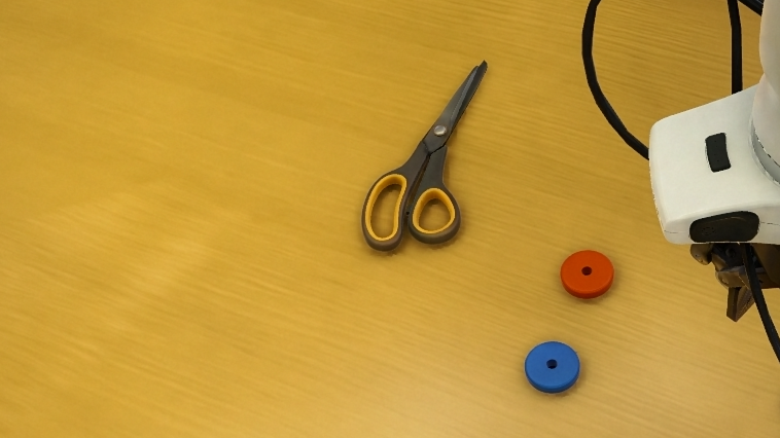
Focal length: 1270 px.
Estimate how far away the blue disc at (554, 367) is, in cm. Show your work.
Real span ≈ 3.8 cm
Edge pixels: (524, 367), (580, 367)
Span in pixels = 580 - 524 = 56 px
Depth = focal length * real span / span in pixels = 1270 * 3.8 / 56 = 86.2 cm
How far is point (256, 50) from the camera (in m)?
1.110
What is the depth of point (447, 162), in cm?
100.2
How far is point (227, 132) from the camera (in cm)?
106.7
